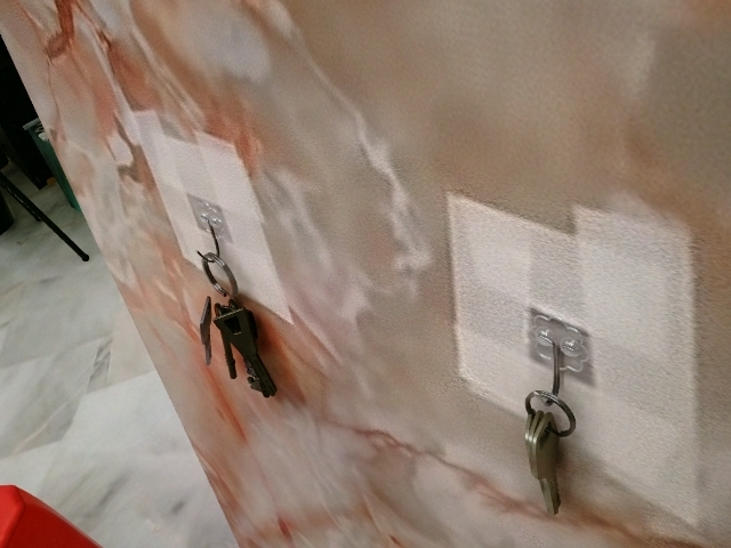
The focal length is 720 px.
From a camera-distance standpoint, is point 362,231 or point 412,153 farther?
point 362,231

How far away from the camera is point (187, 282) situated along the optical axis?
0.47 m

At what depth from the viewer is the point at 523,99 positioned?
204mm

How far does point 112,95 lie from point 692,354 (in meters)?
0.33

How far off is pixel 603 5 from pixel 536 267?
3.52 inches

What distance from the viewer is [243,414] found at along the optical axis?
21.05 inches

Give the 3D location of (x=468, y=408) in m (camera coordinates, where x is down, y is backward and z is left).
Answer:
(0.058, -0.310, -0.045)

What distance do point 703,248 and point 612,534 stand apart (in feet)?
0.48

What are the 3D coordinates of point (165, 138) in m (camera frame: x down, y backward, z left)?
(-0.073, -0.386, 0.108)

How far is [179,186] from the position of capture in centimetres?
40.5

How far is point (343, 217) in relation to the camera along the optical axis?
0.30 m

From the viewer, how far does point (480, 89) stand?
0.701 feet

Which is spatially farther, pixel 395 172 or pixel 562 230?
pixel 395 172

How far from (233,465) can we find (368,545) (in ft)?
0.62

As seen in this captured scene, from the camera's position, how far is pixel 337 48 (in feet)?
0.82

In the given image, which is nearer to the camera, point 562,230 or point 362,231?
point 562,230

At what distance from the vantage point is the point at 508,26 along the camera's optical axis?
0.640ft
